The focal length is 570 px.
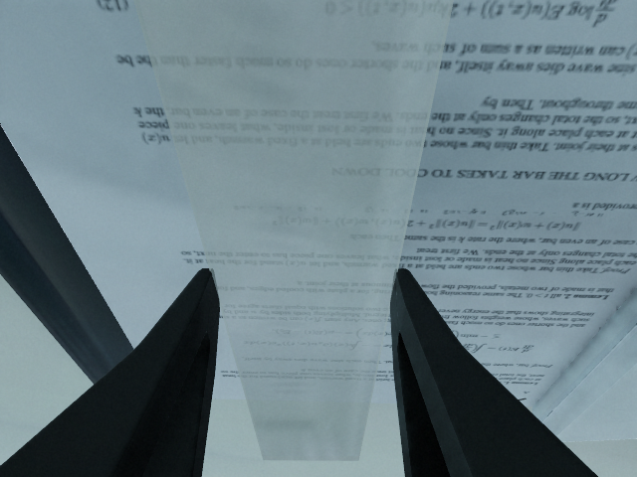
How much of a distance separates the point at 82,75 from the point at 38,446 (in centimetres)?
7.4

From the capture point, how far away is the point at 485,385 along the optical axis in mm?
93

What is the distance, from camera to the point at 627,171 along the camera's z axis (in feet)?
0.447

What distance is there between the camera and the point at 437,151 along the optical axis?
0.434 ft

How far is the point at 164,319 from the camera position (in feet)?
0.366

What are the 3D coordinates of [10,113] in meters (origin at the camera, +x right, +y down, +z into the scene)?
(-0.068, -0.028, 0.126)

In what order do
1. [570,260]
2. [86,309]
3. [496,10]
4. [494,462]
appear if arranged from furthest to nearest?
[86,309], [570,260], [496,10], [494,462]

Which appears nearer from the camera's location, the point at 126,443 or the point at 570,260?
the point at 126,443

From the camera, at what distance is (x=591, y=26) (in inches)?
4.15

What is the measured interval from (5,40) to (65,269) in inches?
3.85

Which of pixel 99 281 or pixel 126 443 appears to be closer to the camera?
pixel 126 443

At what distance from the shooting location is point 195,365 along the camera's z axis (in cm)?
12.7

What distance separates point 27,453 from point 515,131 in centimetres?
11.1

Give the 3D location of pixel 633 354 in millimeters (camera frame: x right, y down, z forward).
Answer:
(101, 37, 183)

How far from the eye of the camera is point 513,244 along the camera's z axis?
0.161 meters

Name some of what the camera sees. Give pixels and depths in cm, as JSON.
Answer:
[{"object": "clear ruler", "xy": [337, 100], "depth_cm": 9.1}]

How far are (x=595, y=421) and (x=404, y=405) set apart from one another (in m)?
0.146

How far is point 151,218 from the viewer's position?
0.510ft
